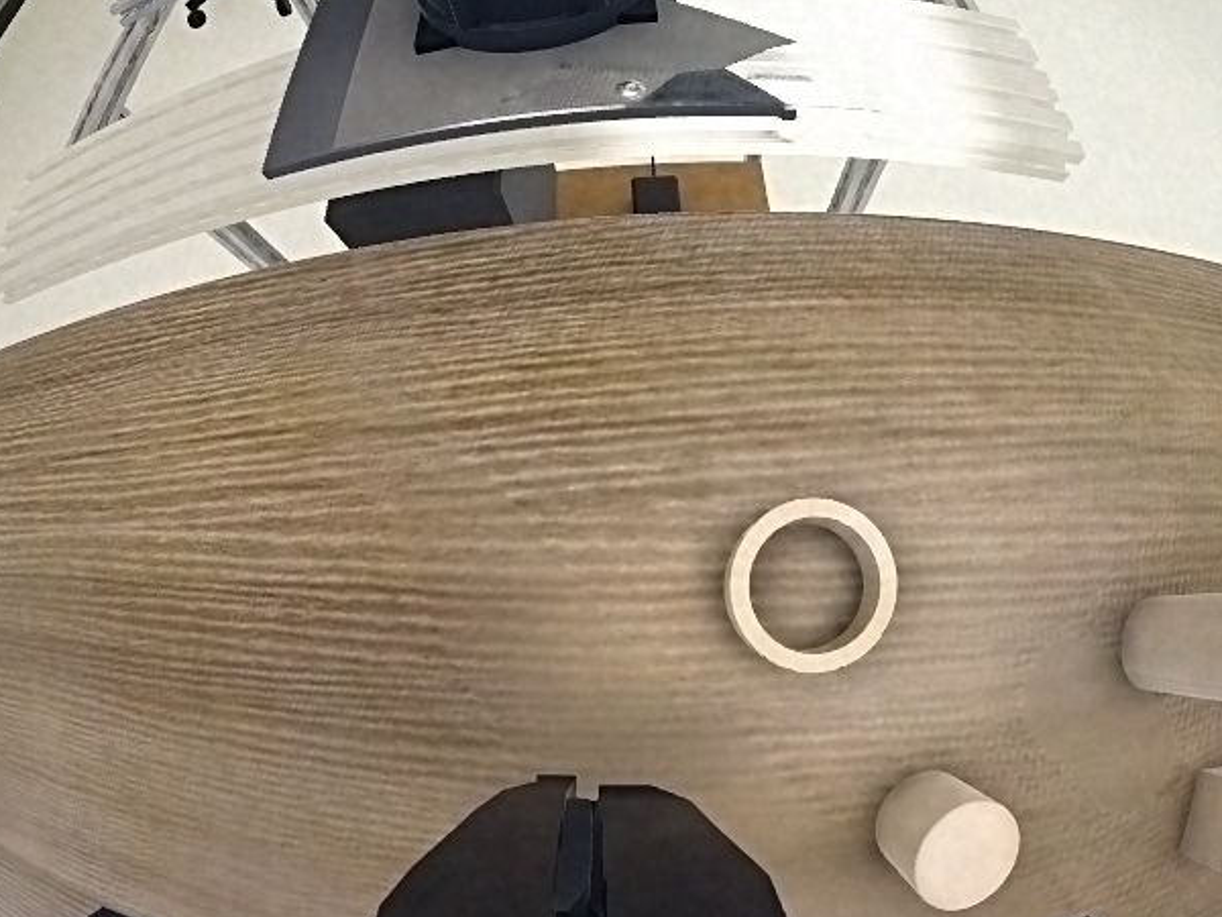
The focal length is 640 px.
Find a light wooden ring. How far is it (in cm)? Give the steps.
Location: (866, 553)
Opposite edges: (810, 497), (810, 671)
Apparent span = 671 - 497 = 174 px
Actual span ~ 4.1 cm
Distance = focal length * actual span / apparent span = 640 * 4.1 / 174 = 15.1 cm
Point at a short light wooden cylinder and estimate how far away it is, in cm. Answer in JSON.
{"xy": [956, 852], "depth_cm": 11.6}
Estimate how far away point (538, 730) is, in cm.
15.8
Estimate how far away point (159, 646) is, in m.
0.171
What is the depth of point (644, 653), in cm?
15.9
